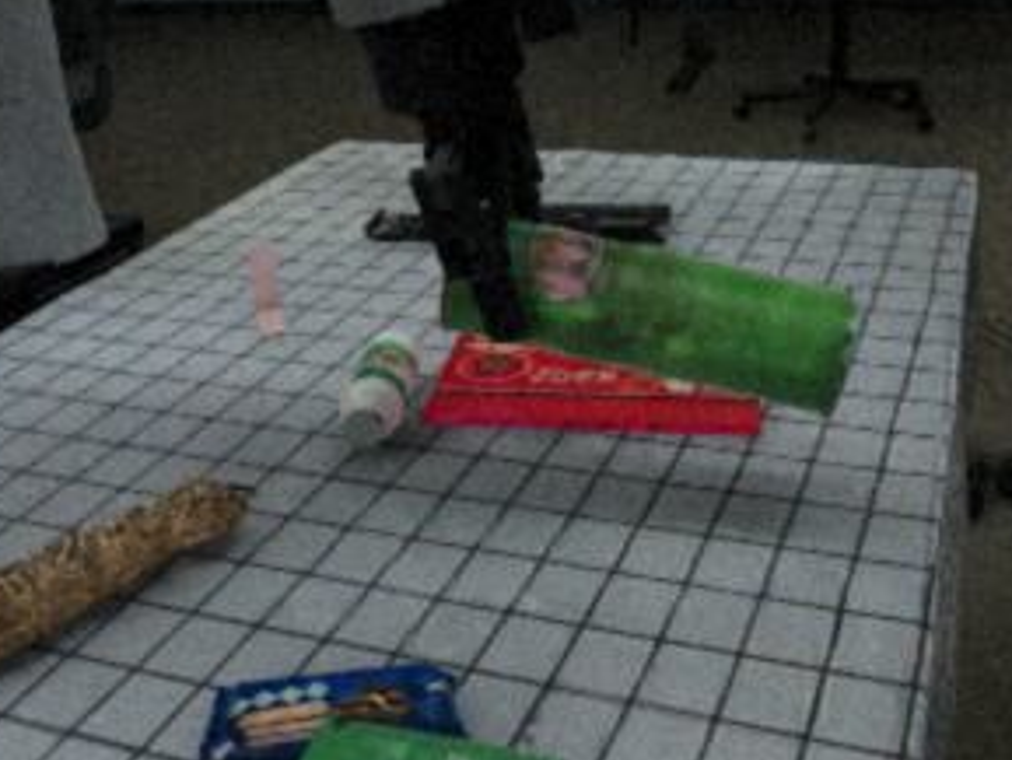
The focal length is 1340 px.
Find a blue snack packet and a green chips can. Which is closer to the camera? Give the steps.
Blue snack packet: pixel (278, 737), depth ≈ 54.0 cm
Green chips can: pixel (761, 344), depth ≈ 64.5 cm
Depths: 54.0 < 64.5
Closer to the camera: blue snack packet
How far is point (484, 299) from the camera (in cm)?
64.8
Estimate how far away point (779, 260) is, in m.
1.074
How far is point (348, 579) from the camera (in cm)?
68.0
